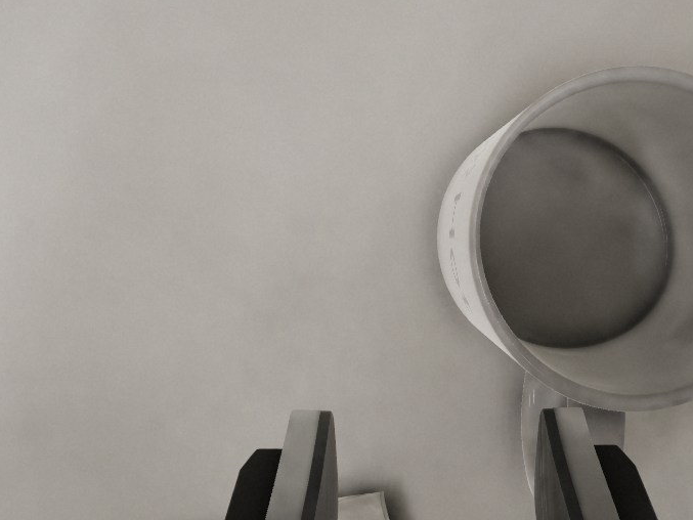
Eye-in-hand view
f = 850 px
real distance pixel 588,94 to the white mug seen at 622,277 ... 0.092 m.
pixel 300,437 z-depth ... 0.133 m.
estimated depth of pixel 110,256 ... 0.302 m.
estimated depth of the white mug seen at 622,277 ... 0.284 m.
